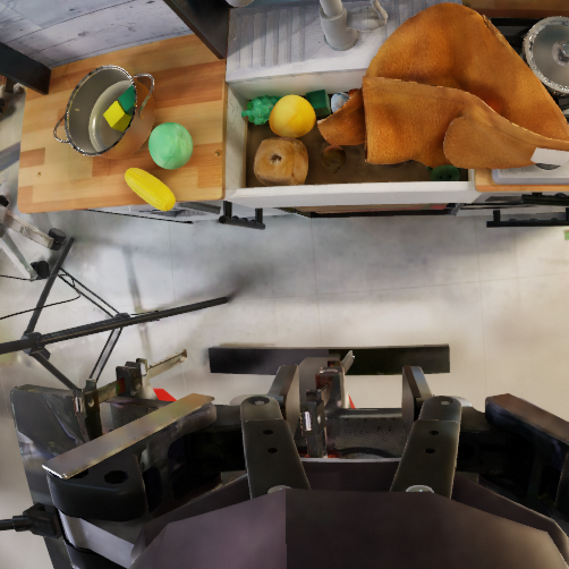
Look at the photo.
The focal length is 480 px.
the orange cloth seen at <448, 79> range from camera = 21 inches.
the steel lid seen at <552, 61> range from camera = 17 inches.
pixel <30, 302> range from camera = 57 inches.
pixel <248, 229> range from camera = 48 inches.
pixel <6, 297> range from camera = 59 inches.
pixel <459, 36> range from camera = 19 inches.
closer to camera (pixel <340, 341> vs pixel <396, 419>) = Pixel <396, 419>.
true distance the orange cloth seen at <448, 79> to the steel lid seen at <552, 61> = 5 inches.
